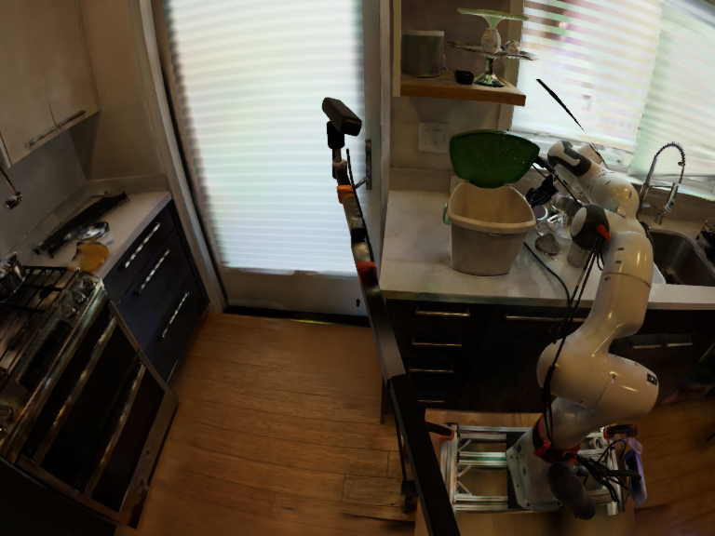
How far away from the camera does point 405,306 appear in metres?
1.133

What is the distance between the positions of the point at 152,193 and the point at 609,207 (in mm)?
1961

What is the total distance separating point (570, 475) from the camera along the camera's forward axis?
1.755 ft

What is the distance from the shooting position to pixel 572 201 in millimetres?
1297

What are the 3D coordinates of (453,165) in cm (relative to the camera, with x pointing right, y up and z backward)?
(29.7, 31.7, -106.8)

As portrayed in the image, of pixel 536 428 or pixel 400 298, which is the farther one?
pixel 400 298

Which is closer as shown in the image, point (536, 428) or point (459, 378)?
point (536, 428)

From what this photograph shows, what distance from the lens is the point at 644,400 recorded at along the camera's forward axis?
46.9cm

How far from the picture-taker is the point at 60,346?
90.2 centimetres

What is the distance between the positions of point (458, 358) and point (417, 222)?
20.78 inches

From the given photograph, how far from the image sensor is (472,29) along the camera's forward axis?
3.567ft

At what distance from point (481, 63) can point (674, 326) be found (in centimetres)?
128.0

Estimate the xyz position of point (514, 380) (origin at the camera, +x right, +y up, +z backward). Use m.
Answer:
(0.632, -0.452, -1.332)

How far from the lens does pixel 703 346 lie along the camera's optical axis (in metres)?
1.107

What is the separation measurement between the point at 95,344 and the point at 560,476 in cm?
148.2

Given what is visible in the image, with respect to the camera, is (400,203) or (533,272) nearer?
(533,272)

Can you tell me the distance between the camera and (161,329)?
1673 mm
